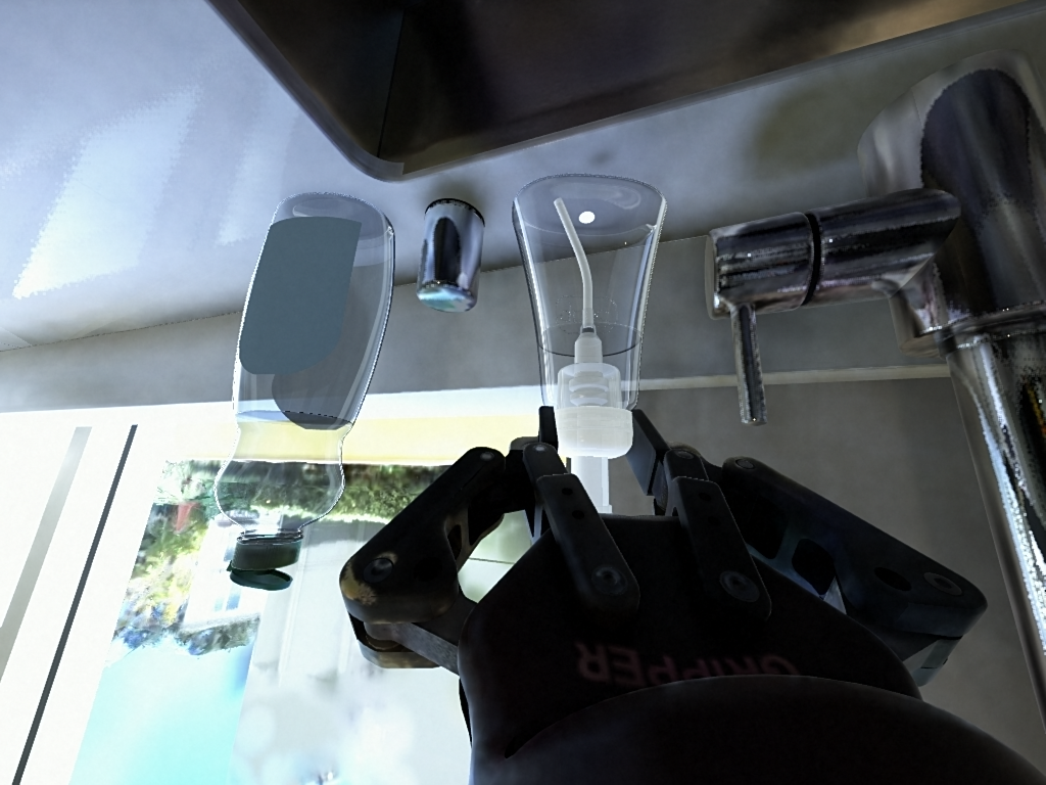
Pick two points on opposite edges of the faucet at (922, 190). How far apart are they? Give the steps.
Actual size ≈ 11.7 cm
Endpoints: (922, 79), (922, 357)
Apparent size = 357 - 79 = 278 px
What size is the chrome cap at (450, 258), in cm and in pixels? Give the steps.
Actual size ≈ 7.1 cm
Endpoints: (445, 312), (456, 199)
Apparent size = √((456 - 445)² + (312 - 199)²) = 114 px
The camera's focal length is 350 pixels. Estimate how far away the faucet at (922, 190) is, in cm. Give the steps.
Distance from the camera = focal length · actual size / apparent size = 350 · 11.7 / 278 = 14.7 cm
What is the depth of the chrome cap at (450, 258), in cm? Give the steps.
Distance from the camera = focal length · actual size / apparent size = 350 · 7.1 / 114 = 21.8 cm
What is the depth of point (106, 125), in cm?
18.4
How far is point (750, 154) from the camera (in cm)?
18.5
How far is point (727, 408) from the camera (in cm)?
23.4
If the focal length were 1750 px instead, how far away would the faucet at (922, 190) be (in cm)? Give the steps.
Distance from the camera = focal length · actual size / apparent size = 1750 · 11.7 / 278 = 73.7 cm
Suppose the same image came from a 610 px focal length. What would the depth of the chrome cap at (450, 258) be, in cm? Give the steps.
Distance from the camera = focal length · actual size / apparent size = 610 · 7.1 / 114 = 38.0 cm
